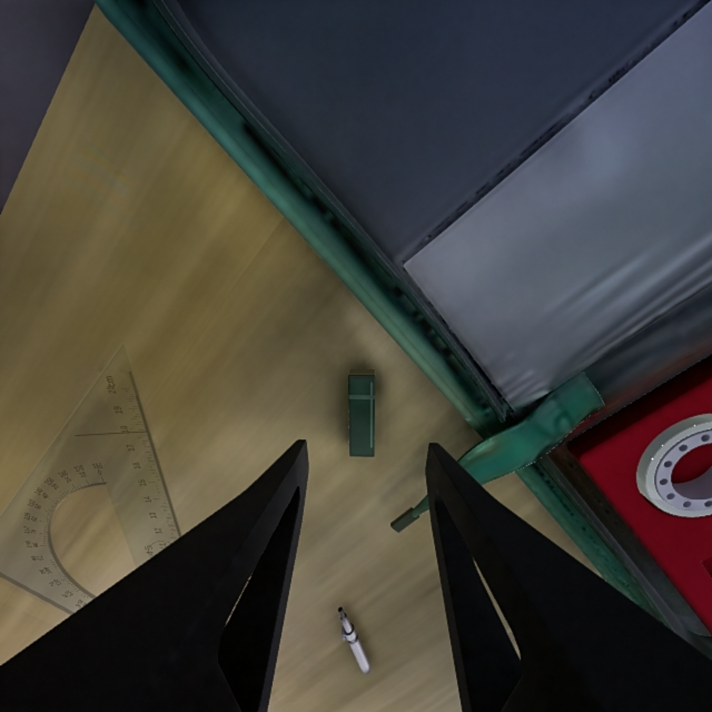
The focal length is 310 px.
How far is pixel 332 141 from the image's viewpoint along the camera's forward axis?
8.1 cm

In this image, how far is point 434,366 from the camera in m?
0.117

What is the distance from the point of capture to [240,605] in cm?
7.8

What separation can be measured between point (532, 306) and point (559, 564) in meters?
0.080

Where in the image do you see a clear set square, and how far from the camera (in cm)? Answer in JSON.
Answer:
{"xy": [131, 461], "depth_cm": 15.2}

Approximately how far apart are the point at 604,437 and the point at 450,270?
0.318ft

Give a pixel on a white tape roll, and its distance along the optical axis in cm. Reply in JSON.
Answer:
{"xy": [649, 477], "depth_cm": 12.4}

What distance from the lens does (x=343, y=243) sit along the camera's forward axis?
94mm

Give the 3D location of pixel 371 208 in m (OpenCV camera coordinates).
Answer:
(0.004, -0.043, 0.090)

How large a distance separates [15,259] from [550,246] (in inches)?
8.05

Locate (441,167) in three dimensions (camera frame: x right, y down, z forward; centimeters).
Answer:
(2.4, -5.3, 8.7)

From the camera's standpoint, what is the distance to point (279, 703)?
205mm

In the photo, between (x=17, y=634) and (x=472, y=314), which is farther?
(x=17, y=634)

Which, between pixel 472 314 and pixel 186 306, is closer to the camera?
pixel 472 314

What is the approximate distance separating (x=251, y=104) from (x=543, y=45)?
0.241ft

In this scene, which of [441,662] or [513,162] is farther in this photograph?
[441,662]

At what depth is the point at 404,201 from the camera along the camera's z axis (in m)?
0.090

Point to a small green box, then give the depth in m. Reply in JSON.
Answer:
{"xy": [356, 387], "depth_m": 0.128}

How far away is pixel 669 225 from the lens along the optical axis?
0.322 ft

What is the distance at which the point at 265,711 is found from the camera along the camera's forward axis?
71 millimetres
